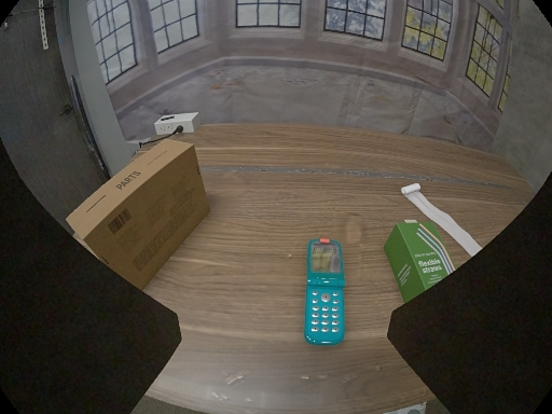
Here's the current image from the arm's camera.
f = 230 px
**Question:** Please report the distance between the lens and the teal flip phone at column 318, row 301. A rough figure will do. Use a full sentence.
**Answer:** Seen from the camera, the teal flip phone at column 318, row 301 lies at a depth of 26 cm.

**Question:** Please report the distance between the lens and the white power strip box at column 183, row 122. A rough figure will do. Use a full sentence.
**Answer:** Seen from the camera, the white power strip box at column 183, row 122 lies at a depth of 63 cm.

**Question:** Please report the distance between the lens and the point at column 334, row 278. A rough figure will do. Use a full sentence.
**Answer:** Seen from the camera, the point at column 334, row 278 lies at a depth of 28 cm.

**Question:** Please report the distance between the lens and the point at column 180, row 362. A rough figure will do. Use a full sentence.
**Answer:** Seen from the camera, the point at column 180, row 362 lies at a depth of 22 cm.

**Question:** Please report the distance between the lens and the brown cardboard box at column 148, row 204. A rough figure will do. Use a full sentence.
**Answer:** Seen from the camera, the brown cardboard box at column 148, row 204 lies at a depth of 26 cm.

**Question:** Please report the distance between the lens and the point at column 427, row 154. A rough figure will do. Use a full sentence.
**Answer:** Seen from the camera, the point at column 427, row 154 lies at a depth of 58 cm.

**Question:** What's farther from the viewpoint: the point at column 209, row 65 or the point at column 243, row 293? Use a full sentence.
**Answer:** Between the point at column 209, row 65 and the point at column 243, row 293, the more distant from the lens is the point at column 209, row 65.

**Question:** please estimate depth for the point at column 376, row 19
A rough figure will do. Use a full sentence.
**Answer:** The point at column 376, row 19 sits 42 cm from the camera.

